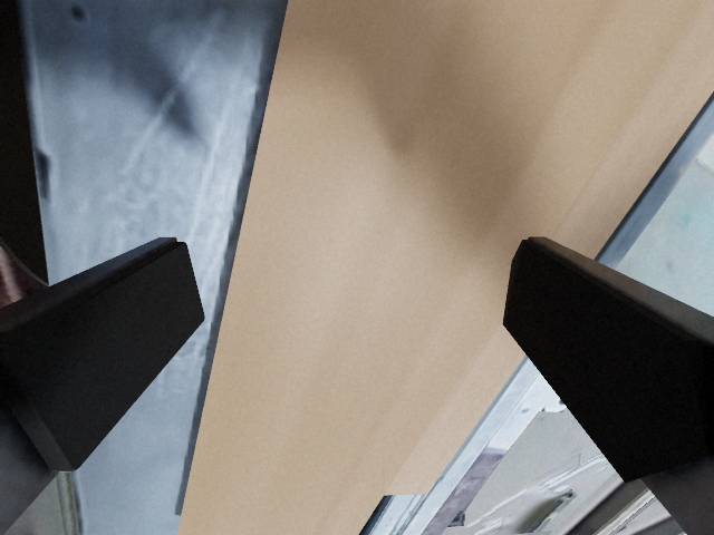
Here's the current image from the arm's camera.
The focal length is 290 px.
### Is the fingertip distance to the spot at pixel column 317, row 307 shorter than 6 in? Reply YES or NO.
YES

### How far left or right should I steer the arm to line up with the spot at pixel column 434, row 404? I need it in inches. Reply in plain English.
2.3 in right, more or less.

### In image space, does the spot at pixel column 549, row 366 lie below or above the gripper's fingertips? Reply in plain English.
The spot at pixel column 549, row 366 appears below the gripper's fingertips in the shot.

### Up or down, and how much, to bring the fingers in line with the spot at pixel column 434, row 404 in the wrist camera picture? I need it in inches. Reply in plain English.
Target offset 5.6 in down.

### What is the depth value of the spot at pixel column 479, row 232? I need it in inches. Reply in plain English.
The spot at pixel column 479, row 232 sits about 6.1 in away.

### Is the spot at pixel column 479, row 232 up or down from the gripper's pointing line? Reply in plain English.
It's down.

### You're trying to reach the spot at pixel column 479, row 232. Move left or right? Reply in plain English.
Right, judging by the image.

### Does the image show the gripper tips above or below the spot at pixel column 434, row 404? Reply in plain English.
In the image, the gripper tips are above the spot at pixel column 434, row 404.

